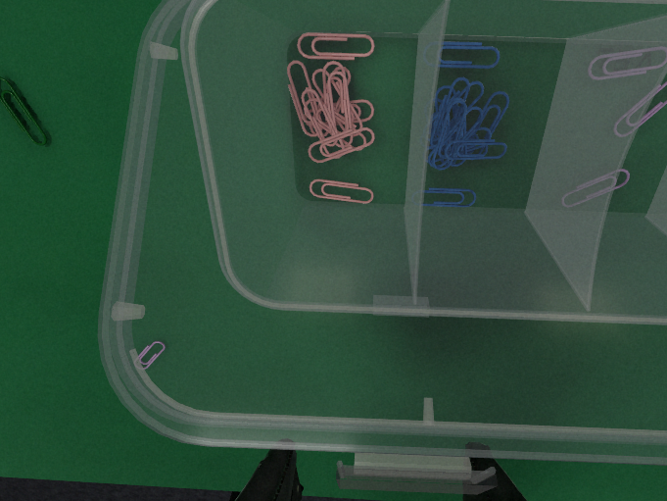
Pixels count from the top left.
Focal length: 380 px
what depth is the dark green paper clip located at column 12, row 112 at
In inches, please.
6.5 in

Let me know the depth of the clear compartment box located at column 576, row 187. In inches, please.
2.3 in

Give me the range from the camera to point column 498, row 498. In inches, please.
2.7 in

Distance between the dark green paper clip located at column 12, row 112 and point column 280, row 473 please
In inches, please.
7.1 in

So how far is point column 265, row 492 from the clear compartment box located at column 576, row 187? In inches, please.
3.1 in

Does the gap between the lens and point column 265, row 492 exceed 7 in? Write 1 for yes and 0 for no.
0

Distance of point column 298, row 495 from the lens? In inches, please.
3.6 in

